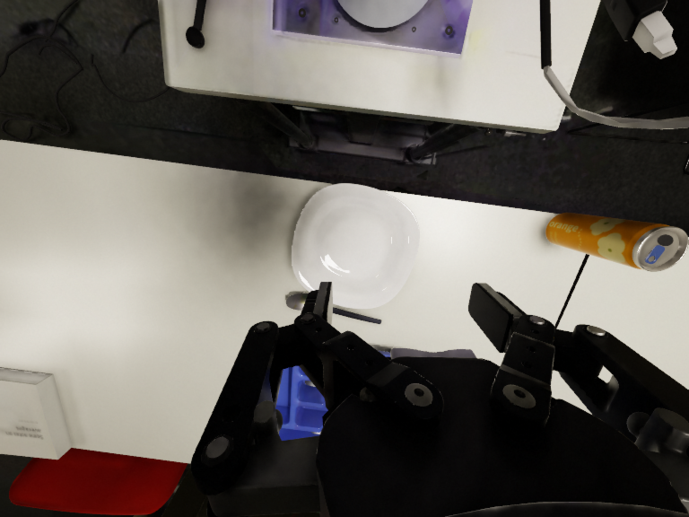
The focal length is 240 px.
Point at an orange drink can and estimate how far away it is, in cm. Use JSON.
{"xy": [645, 251], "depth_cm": 29.3}
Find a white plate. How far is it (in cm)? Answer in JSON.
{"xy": [342, 223], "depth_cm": 43.5}
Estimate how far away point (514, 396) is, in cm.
6.1
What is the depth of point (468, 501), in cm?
4.8
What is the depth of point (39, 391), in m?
0.545
